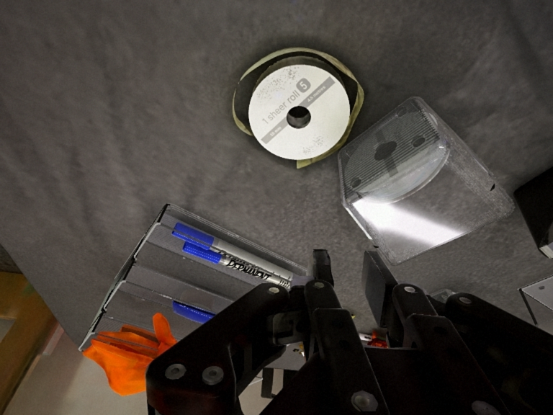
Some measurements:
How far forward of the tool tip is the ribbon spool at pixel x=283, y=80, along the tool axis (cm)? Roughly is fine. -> approximately 9 centimetres
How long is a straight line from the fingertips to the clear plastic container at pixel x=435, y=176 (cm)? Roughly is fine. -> approximately 9 centimetres
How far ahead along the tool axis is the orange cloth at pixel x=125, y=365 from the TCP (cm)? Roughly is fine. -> approximately 14 centimetres
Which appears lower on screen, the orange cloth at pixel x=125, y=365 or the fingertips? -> the orange cloth at pixel x=125, y=365
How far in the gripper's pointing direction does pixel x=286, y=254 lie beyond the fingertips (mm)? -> approximately 221 millimetres
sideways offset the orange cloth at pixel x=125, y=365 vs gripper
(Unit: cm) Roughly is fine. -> 23 centimetres left
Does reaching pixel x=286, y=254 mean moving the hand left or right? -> left
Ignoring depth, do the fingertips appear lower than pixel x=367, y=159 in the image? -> yes
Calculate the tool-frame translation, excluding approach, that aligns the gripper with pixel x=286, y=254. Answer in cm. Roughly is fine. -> 4 centimetres left, 9 centimetres down
